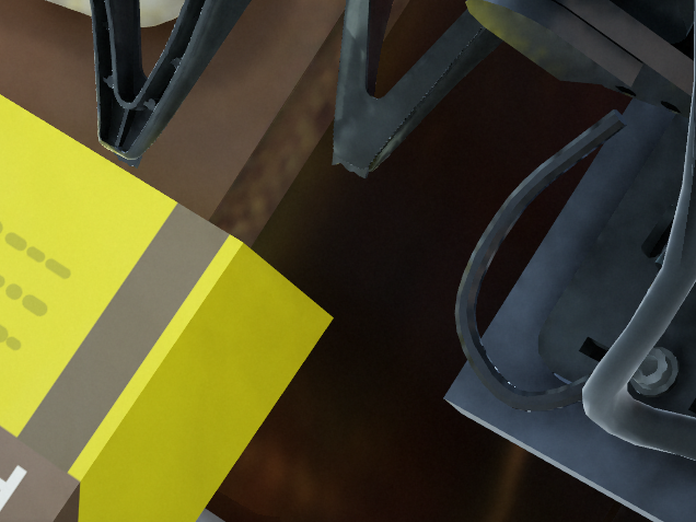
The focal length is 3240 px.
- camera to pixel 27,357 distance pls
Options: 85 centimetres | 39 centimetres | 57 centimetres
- 85 centimetres
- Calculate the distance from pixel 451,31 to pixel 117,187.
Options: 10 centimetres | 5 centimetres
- 10 centimetres
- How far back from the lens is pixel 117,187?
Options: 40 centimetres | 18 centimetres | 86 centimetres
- 86 centimetres
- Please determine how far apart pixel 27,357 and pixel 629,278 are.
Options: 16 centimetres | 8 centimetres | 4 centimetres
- 16 centimetres
